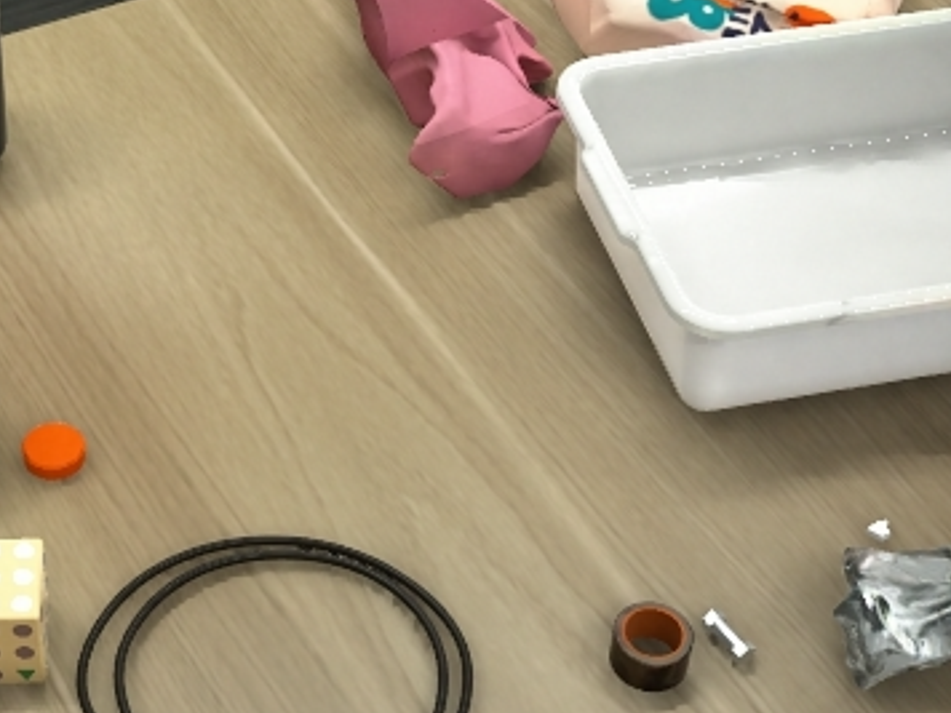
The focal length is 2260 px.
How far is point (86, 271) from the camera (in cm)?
149.6
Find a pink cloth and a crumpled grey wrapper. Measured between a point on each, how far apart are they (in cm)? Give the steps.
Pink cloth: pixel (431, 44), depth ≈ 161.2 cm
Crumpled grey wrapper: pixel (906, 586), depth ≈ 123.1 cm
Offset across the image ≈ 39.0 cm
Depth offset = 161.2 - 123.1 = 38.1 cm
Total distance = sqrt(offset across the image^2 + depth offset^2) = sqrt(39.0^2 + 38.1^2) = 54.5 cm
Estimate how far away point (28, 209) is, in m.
1.54
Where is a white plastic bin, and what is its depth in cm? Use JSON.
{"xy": [800, 166], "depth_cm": 156.9}
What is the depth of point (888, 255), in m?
1.50
